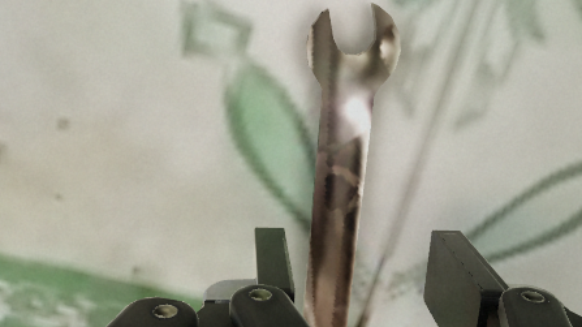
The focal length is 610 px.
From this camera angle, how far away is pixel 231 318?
4.70 inches

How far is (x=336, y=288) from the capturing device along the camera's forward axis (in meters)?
0.20

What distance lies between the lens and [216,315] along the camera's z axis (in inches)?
4.85

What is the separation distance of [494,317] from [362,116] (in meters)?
0.08

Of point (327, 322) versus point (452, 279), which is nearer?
point (452, 279)

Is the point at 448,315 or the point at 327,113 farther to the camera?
the point at 327,113

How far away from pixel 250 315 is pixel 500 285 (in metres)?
0.06

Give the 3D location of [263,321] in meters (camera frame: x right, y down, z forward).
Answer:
(-0.005, 0.029, 0.111)

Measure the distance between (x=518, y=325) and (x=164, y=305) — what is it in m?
0.07

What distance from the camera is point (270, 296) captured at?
0.12 meters

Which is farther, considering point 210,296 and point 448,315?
point 448,315

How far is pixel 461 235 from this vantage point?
0.17m

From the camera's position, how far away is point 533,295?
0.12 metres

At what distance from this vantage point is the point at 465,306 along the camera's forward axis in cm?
14.2

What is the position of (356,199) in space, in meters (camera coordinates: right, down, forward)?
(0.021, 0.012, 0.196)

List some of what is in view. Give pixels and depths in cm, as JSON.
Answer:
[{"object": "wrench", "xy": [349, 106], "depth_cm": 18.8}]

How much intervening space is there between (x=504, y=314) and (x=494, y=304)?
1.2 cm

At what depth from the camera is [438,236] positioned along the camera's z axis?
0.536 feet
